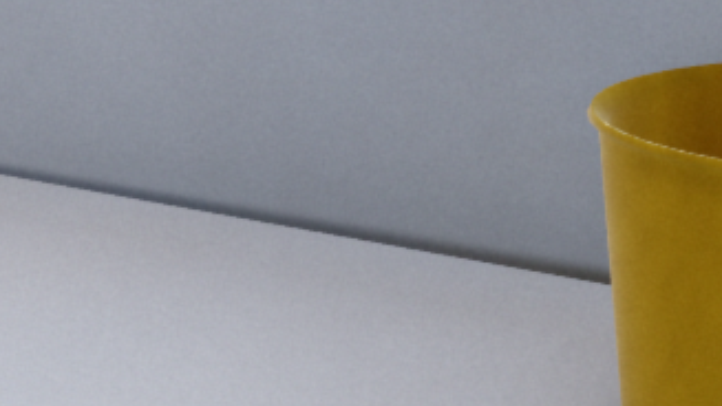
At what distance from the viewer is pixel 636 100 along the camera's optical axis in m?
0.31

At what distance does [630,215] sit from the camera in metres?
0.26

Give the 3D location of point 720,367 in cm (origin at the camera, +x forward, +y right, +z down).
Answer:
(24.6, 8.1, 3.7)

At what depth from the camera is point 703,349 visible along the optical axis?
248 mm

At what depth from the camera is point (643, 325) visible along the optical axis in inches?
10.49

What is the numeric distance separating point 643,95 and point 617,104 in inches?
0.66

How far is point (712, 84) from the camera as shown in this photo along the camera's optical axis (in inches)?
12.96

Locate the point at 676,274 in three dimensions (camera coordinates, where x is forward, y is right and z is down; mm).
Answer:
(249, 72, 16)

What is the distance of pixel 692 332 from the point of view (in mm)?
249

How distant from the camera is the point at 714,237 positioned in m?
0.24

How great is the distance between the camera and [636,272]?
0.26 meters

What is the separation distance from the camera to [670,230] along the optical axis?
24.7 cm

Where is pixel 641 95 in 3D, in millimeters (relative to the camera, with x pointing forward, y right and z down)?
(313, 79, -30)
